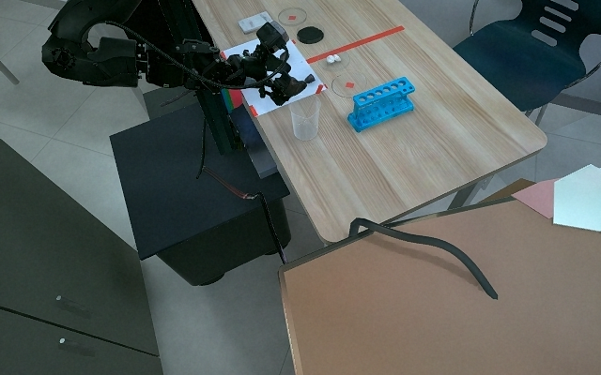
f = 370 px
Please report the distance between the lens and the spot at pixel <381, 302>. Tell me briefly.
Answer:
Estimated at 685 mm.
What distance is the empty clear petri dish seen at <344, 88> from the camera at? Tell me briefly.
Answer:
Close to 1000 mm.
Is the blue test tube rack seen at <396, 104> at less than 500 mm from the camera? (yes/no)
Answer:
No
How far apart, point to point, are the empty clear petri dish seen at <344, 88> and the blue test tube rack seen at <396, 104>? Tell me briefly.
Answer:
Close to 153 mm.
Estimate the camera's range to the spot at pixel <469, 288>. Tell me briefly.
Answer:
Close to 688 mm.
